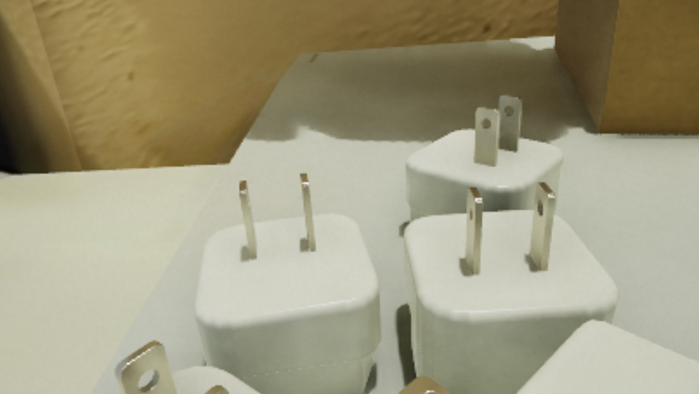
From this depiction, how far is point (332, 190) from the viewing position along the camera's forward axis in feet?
0.637

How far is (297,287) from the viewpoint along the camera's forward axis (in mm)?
101

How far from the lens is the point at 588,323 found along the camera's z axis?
7.0cm

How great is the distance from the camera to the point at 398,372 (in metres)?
0.113

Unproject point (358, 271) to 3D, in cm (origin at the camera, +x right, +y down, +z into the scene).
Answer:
(0.2, 1.5, 10.5)

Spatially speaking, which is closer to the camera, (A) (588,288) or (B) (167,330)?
(A) (588,288)

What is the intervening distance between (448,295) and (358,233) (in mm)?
29

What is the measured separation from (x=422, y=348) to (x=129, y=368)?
56 millimetres

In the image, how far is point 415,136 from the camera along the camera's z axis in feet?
0.783

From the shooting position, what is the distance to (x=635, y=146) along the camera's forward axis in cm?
21.2

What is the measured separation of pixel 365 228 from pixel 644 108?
0.130 m

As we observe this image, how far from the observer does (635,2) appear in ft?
0.655

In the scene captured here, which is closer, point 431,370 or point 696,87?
point 431,370

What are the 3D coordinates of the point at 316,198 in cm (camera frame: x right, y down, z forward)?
(-1.2, 0.1, 18.9)

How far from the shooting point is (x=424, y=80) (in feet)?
1.060

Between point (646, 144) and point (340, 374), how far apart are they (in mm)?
170

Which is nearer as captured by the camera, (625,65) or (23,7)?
(625,65)

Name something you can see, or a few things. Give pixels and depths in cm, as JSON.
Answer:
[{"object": "white cube travel adapter", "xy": [307, 323], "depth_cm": 9.6}]
